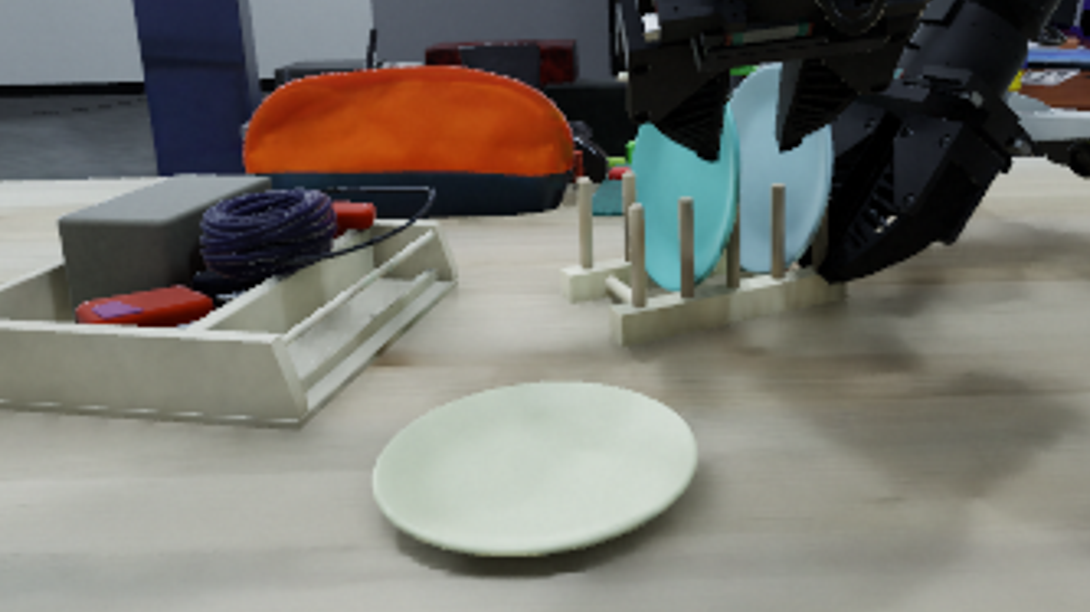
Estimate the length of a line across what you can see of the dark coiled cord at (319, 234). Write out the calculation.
Physical size ≈ 3.6 cm
Opposite edges: (312, 190), (323, 259)
Apparent size = √((323 − 312)² + (259 − 190)²) = 70 px
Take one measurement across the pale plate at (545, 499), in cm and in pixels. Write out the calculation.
Physical size ≈ 11.3 cm
Opposite edges: (373, 469), (697, 469)
Apparent size = 697 − 373 = 324 px
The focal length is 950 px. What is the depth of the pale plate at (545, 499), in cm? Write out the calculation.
Distance from the camera = focal length × physical size / apparent size = 950 × 11.3 / 324 = 33.1 cm
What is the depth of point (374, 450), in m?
0.37
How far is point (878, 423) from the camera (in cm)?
37.8
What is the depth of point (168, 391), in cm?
38.7
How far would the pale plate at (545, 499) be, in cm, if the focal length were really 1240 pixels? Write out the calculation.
Distance from the camera = focal length × physical size / apparent size = 1240 × 11.3 / 324 = 43.2 cm
